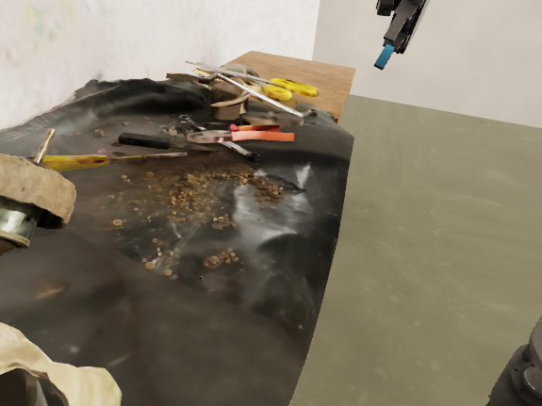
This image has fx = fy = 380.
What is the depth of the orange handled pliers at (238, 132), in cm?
68.1
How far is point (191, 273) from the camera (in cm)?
36.3
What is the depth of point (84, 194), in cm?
45.3
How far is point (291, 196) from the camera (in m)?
0.509
